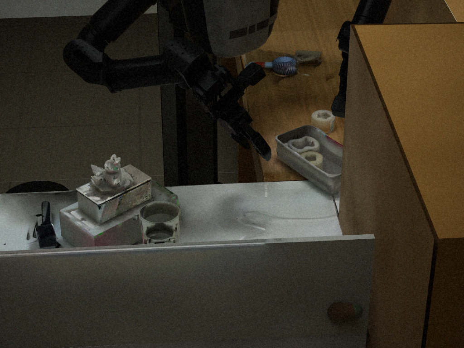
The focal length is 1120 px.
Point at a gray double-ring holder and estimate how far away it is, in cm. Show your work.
Pixel: (148, 237)
Endpoints: (139, 223), (181, 221)
Size in pixels = √((181 − 139)² + (223 − 221)²) = 42 px
Actual size ≈ 9.1 cm
Depth = focal length × actual size ÷ size in pixels = 1120 × 9.1 ÷ 42 = 242.7 cm
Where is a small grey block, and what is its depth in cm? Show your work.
Pixel: (312, 60)
Endpoints: (294, 57), (320, 57)
Size in pixels = 320 − 294 = 26 px
Actual size ≈ 8.3 cm
Depth = focal length × actual size ÷ size in pixels = 1120 × 8.3 ÷ 26 = 357.5 cm
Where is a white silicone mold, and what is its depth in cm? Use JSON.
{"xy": [301, 141], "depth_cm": 306.1}
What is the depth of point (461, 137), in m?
2.110
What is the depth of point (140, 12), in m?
2.788
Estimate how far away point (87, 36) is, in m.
2.767
